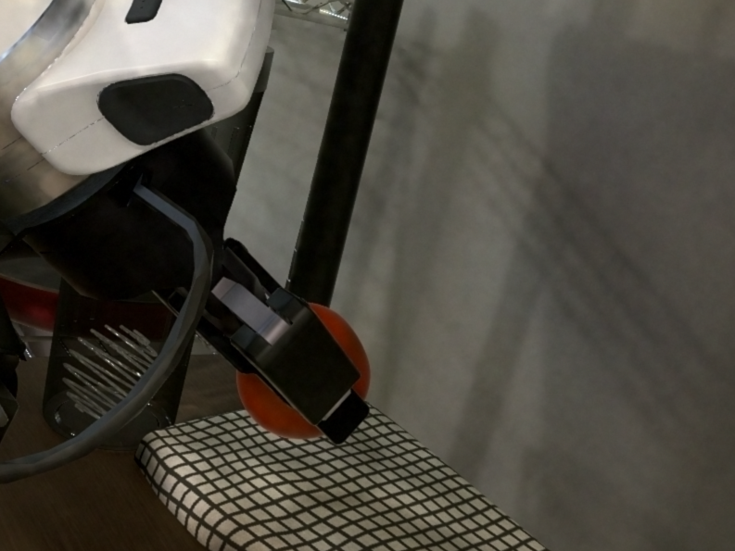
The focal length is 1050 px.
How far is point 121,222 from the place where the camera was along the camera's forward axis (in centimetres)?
34.2

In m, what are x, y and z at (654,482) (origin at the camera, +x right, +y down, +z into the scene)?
(0.165, 0.119, 0.611)

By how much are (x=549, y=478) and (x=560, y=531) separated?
33 millimetres

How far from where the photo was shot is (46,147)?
1.005ft

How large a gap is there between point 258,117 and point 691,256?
0.523 metres

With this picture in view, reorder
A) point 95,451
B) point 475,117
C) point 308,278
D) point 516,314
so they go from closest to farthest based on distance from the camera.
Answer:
point 95,451
point 308,278
point 516,314
point 475,117

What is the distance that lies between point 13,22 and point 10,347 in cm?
9.2

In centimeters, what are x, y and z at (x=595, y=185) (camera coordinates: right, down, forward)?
(14.3, -5.6, 66.0)

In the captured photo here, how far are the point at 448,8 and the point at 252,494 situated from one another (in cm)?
43.3

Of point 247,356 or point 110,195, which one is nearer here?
point 110,195

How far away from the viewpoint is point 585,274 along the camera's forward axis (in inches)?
26.08

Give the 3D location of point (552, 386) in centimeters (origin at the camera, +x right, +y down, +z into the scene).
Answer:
(11.9, 7.1, 67.9)

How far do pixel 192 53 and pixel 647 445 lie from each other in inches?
16.57

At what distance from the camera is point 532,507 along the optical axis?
688 mm

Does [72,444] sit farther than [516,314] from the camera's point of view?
No

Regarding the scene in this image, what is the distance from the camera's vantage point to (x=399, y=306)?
0.814 metres

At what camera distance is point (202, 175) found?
360 mm

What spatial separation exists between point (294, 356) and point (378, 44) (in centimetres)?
30.7

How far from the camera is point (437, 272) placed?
2.556ft

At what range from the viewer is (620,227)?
64.2cm

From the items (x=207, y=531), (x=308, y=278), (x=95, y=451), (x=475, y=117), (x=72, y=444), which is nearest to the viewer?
(x=72, y=444)

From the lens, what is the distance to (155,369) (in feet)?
0.893

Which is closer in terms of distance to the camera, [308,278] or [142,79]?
[142,79]
